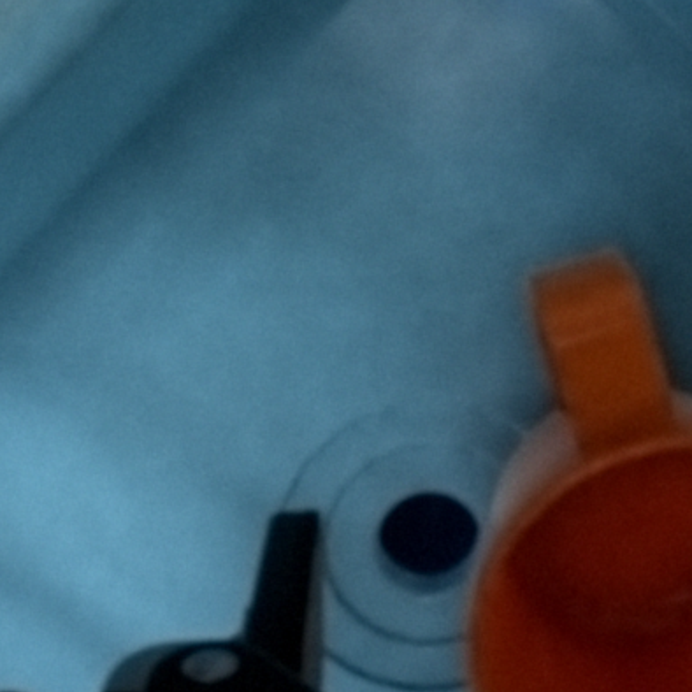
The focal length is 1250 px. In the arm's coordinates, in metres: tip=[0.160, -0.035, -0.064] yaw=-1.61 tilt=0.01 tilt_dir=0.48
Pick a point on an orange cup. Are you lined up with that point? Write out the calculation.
Orange cup: pixel (615, 591)
Where the gripper would land: (601, 465)
Gap right in the image ≈ 0.003 m
Gap up in the image ≈ -0.021 m
Image right, in the arm's axes = (cos(yaw), sin(yaw)) = (cos(-1.61), sin(-1.61)) = (-0.039, -0.999)
Image up, in the arm's axes = (-sin(yaw), cos(yaw)) = (0.999, -0.039)
Move = gap right * image right + gap up * image up = 0.003 * (-0.039, -0.999) + (-0.021) * (0.999, -0.039) = (-0.021, -0.002) m
Target = tip + move = (0.160, -0.035) + (-0.021, -0.002) = (0.139, -0.037) m
Distance to move = sqrt((-0.021)^2 + (-0.002)^2) = 0.021 m
Lined up (within 0.02 m)? 0.021 >= 0.02, so no
